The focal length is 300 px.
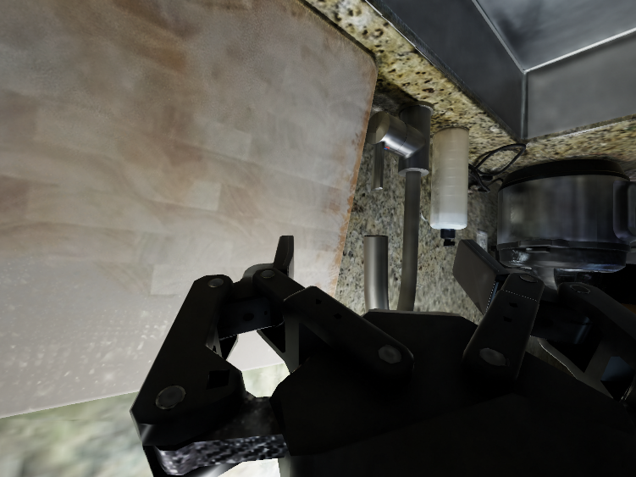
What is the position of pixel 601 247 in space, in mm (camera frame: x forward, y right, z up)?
(573, 551, -18)

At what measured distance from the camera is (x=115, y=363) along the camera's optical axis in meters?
0.241

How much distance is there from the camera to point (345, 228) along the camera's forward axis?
37.4cm

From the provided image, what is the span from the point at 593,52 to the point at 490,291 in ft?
2.136

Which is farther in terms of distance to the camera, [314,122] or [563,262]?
[563,262]

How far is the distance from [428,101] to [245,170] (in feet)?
1.064

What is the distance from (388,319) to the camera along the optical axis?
95mm

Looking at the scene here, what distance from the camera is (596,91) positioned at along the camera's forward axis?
1.643 ft

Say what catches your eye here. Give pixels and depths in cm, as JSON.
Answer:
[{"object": "black power cord", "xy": [489, 176], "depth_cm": 73.2}, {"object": "white soap bottle", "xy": [448, 180], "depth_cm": 51.1}, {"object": "tap faucet", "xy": [417, 152], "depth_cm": 44.7}, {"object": "tap lever handle", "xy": [386, 128], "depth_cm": 40.2}]

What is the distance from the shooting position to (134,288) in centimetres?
24.0

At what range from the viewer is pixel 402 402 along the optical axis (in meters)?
0.068

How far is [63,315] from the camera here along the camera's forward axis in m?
0.216

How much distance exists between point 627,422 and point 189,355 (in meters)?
0.103

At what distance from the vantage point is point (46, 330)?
0.211 meters

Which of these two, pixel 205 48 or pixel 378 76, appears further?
pixel 378 76

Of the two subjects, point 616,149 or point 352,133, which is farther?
point 616,149

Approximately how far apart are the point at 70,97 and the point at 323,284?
0.283m

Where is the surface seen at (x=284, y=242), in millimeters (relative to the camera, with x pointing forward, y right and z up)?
(145, -16, -2)
